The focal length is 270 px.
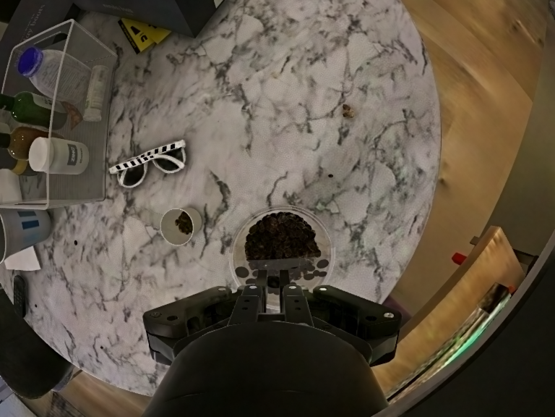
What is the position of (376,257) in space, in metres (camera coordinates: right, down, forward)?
(0.145, 0.071, 0.367)

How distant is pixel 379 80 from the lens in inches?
13.58

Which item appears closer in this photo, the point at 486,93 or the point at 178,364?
the point at 178,364

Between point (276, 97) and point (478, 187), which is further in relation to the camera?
point (478, 187)

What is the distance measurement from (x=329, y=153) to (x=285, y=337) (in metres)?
0.319

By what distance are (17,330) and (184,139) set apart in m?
0.926

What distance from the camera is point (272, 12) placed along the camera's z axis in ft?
1.100

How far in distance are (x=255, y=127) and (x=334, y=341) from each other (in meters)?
0.324

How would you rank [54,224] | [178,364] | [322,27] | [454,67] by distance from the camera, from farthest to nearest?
1. [454,67]
2. [54,224]
3. [322,27]
4. [178,364]

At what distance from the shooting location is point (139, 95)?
34.6cm

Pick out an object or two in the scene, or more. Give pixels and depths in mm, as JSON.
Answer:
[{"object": "small translucent cup", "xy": [169, 225], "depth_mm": 337}, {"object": "yellow packet", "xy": [139, 43], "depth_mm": 336}, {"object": "white patterned sunglasses", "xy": [131, 177], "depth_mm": 352}]

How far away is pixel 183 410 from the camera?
0.039 meters

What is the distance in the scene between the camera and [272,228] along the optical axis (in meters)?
0.268

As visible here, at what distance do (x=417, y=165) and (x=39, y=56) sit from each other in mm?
558

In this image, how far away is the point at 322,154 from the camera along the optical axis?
355mm

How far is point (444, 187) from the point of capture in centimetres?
107.0

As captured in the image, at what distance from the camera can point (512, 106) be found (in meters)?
1.024

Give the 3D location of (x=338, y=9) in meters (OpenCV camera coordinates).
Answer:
(0.097, -0.315, 0.334)
